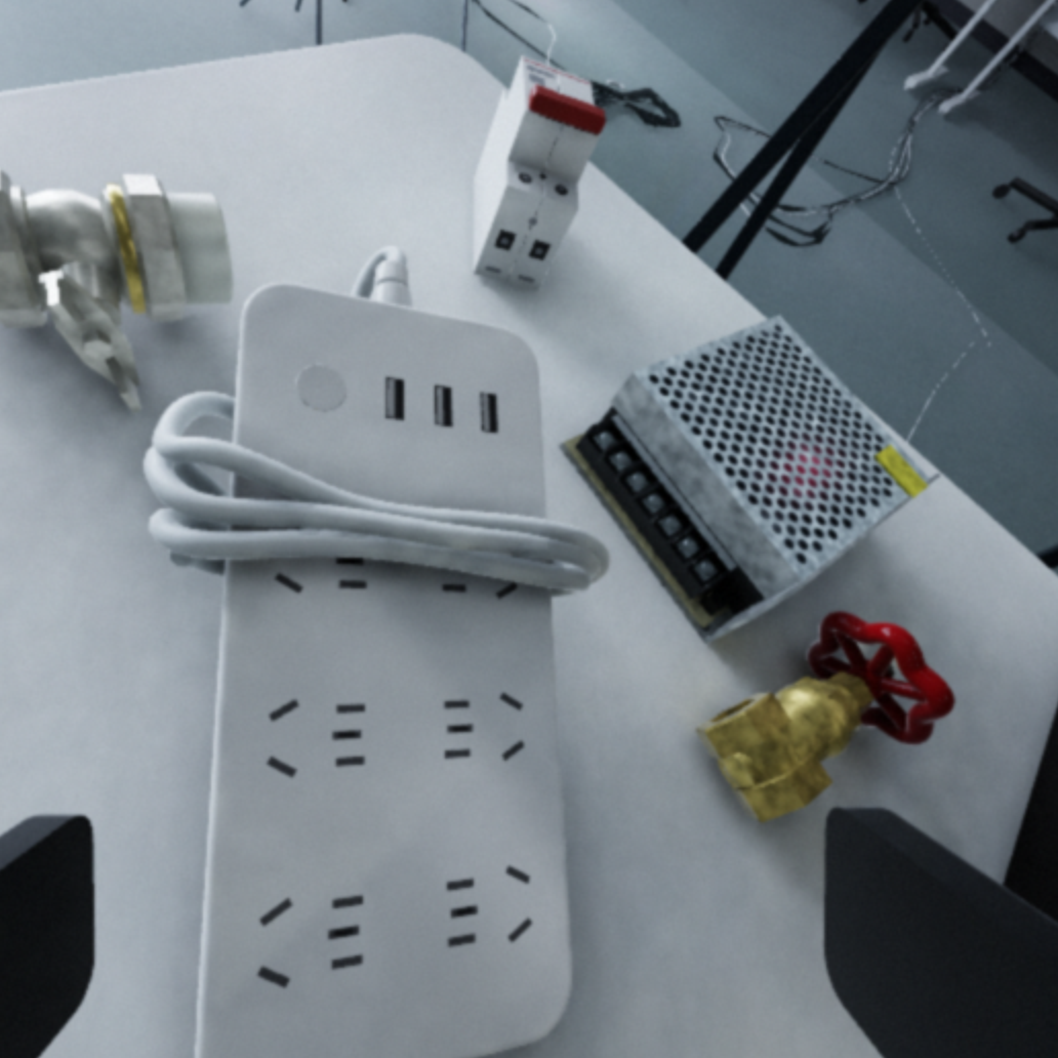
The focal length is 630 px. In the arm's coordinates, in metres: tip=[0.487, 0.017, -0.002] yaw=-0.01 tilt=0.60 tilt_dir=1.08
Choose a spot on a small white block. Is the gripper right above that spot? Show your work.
Small white block: at (523, 242)
Spot straight below the gripper: (376, 857)
Gap right in the image ≈ 0.051 m
Gap up in the image ≈ 0.253 m
Image right, in the arm's axes = (cos(yaw), sin(yaw)) = (cos(-0.01), sin(-0.01)) = (1.000, -0.010)
Image up, in the arm's axes = (-sin(yaw), cos(yaw)) = (0.010, 1.000)
Move = gap right × image right + gap up × image up = 0.051 × (1.000, -0.010) + 0.253 × (0.010, 1.000) = (0.054, 0.252) m
Goal = tip + move = (0.487, 0.017) + (0.054, 0.252) = (0.541, 0.269) m
Distance to move = √(0.054² + 0.252²) = 0.258 m
Lined up (within 0.02 m)? 0.258 ≥ 0.02, so no
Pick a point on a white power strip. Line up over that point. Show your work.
White power strip: at (421, 710)
Spot straight below the gripper: (376, 857)
Gap right in the image ≈ 0.007 m
Gap up in the image ≈ 0.031 m
Image right, in the arm's axes = (cos(yaw), sin(yaw)) = (cos(-0.01), sin(-0.01)) = (1.000, -0.010)
Image up, in the arm's axes = (-sin(yaw), cos(yaw)) = (0.010, 1.000)
Move = gap right × image right + gap up × image up = 0.007 × (1.000, -0.010) + 0.031 × (0.010, 1.000) = (0.007, 0.031) m
Goal = tip + move = (0.487, 0.017) + (0.007, 0.031) = (0.494, 0.048) m
Distance to move = √(0.007² + 0.031²) = 0.032 m
Lined up before moving (within 0.02 m)? 0.032 ≥ 0.02, so no
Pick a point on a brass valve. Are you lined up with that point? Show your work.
Brass valve: at (784, 735)
Spot straight below the gripper: (376, 857)
Gap right in the image ≈ 0.133 m
Gap up in the image ≈ 0.037 m
Image right, in the arm's axes = (cos(yaw), sin(yaw)) = (cos(-0.01), sin(-0.01)) = (1.000, -0.010)
Image up, in the arm's axes = (-sin(yaw), cos(yaw)) = (0.010, 1.000)
Move = gap right × image right + gap up × image up = 0.133 × (1.000, -0.010) + 0.037 × (0.010, 1.000) = (0.133, 0.036) m
Goal = tip + move = (0.487, 0.017) + (0.133, 0.036) = (0.620, 0.053) m
Distance to move = √(0.133² + 0.036²) = 0.138 m
Lined up (within 0.02 m)? 0.138 ≥ 0.02, so no
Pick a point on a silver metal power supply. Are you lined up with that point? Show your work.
Silver metal power supply: at (714, 429)
Spot straight below the gripper: (376, 857)
Gap right in the image ≈ 0.120 m
Gap up in the image ≈ 0.148 m
Image right, in the arm's axes = (cos(yaw), sin(yaw)) = (cos(-0.01), sin(-0.01)) = (1.000, -0.010)
Image up, in the arm's axes = (-sin(yaw), cos(yaw)) = (0.010, 1.000)
Move = gap right × image right + gap up × image up = 0.120 × (1.000, -0.010) + 0.148 × (0.010, 1.000) = (0.121, 0.147) m
Goal = tip + move = (0.487, 0.017) + (0.121, 0.147) = (0.608, 0.164) m
Distance to move = √(0.121² + 0.147²) = 0.190 m
Lined up (within 0.02 m)? 0.190 ≥ 0.02, so no
